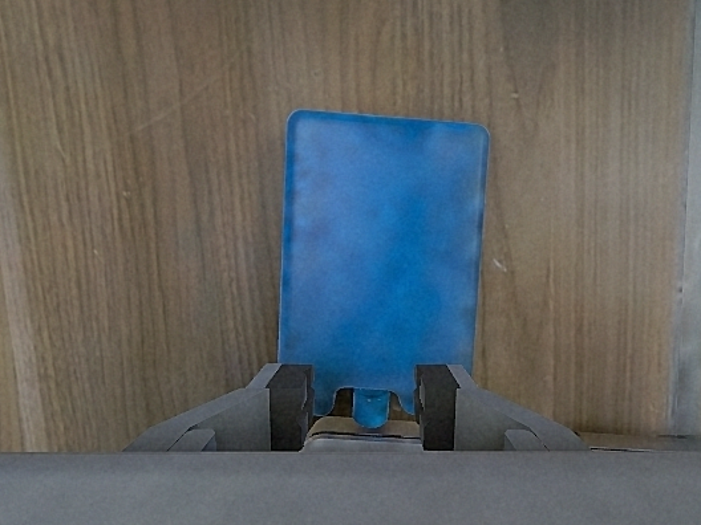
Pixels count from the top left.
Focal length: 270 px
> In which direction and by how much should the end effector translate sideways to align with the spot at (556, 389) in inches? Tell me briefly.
4.0 in right, more or less.
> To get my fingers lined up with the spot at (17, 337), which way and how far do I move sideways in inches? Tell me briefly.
Estimate: 7.1 in left.
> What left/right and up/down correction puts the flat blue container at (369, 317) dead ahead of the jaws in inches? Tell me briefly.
0.1 in right and 0.5 in up, roughly.
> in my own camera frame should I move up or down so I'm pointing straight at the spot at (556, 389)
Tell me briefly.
Camera frame says down.
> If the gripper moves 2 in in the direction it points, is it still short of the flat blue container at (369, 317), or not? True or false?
false
